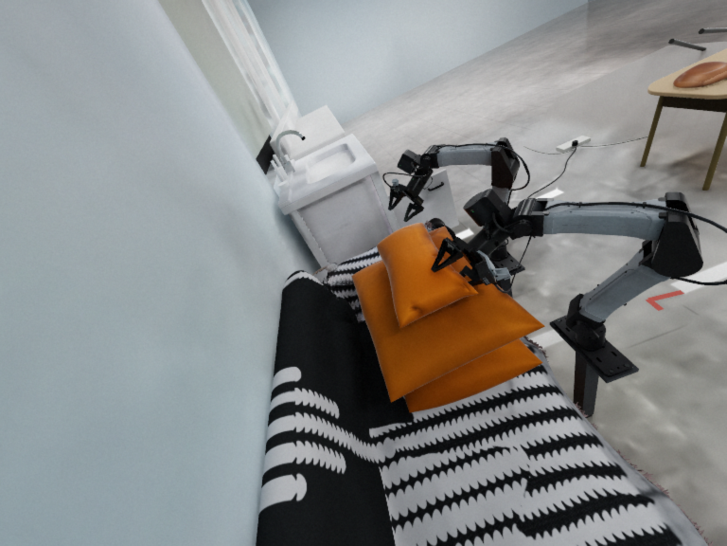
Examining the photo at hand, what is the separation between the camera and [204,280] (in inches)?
30.22

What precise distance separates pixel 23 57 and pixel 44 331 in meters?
0.523

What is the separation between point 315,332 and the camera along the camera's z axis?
39.23 inches

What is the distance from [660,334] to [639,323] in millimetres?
70

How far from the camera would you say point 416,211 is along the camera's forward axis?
1.137 meters

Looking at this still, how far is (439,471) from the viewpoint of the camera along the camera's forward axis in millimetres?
745

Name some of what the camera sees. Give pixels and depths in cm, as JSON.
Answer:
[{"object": "small oblong orange cushion", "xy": [404, 271], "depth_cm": 76.8}, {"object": "table", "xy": [698, 101], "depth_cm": 147.3}]

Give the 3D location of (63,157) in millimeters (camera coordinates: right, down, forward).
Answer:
(-533, -205, 527)

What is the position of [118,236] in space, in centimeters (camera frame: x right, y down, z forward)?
(-47.0, -7.0, 56.8)

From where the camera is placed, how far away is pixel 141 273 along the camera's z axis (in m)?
0.583

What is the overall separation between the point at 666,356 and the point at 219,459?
147.9cm

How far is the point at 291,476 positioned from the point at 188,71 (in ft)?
5.131

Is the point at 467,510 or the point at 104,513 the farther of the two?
the point at 467,510

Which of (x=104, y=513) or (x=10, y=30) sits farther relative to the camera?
(x=10, y=30)

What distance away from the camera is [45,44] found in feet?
1.955

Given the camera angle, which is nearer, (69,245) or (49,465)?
(49,465)

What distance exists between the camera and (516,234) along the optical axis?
0.648m

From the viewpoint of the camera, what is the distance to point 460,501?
2.239 ft
